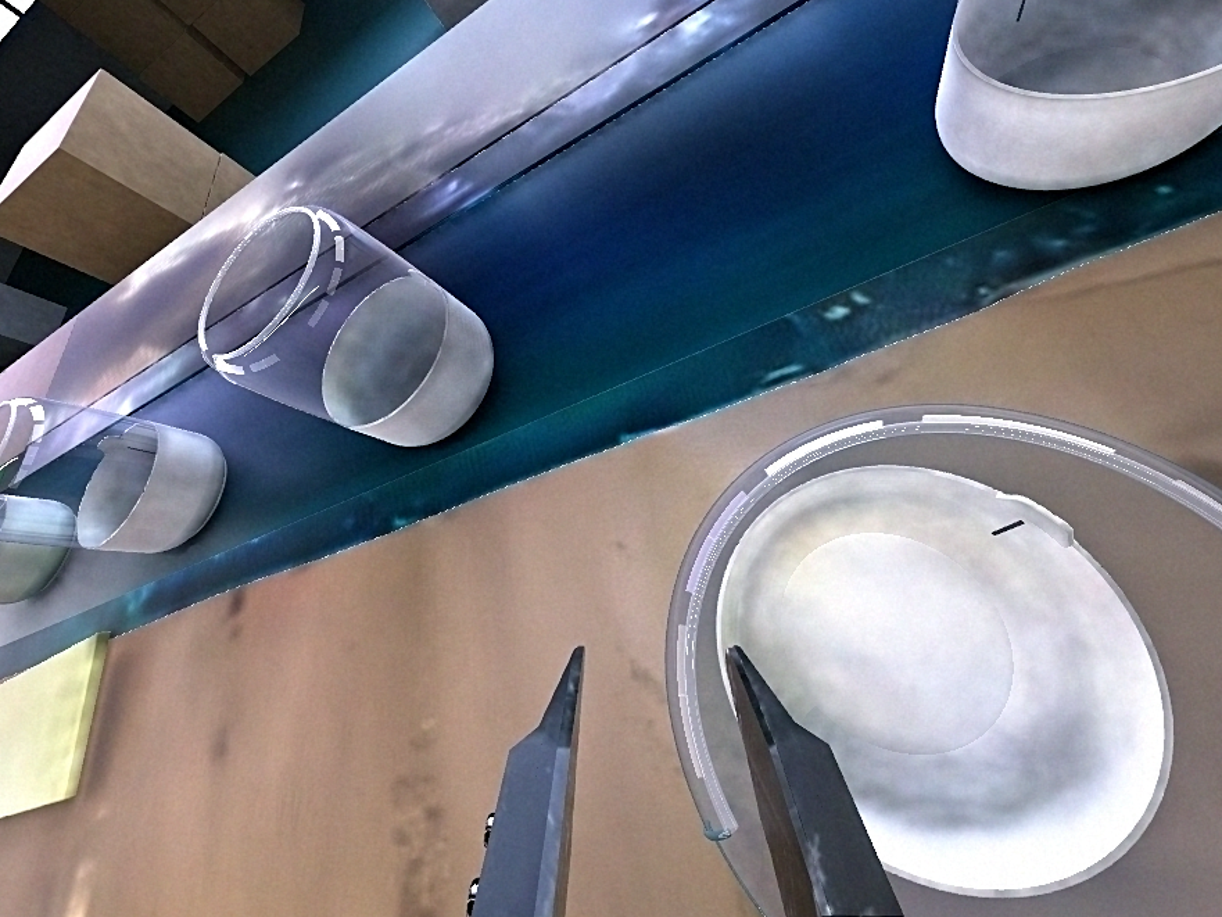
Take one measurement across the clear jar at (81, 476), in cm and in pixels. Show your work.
Actual span ~ 16.1 cm
Opposite edges: (73, 547), (89, 408)
Apparent span = sqrt((89 - 73)**2 + (547 - 408)**2) = 140 px
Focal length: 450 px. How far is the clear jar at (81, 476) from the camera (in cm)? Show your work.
Distance = focal length * actual span / apparent span = 450 * 16.1 / 140 = 51.8 cm
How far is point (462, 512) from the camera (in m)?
0.433
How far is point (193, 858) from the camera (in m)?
0.428
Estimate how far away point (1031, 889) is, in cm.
16.3
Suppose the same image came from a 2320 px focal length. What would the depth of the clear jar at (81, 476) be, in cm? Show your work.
Distance = focal length * actual span / apparent span = 2320 * 16.1 / 140 = 266.8 cm
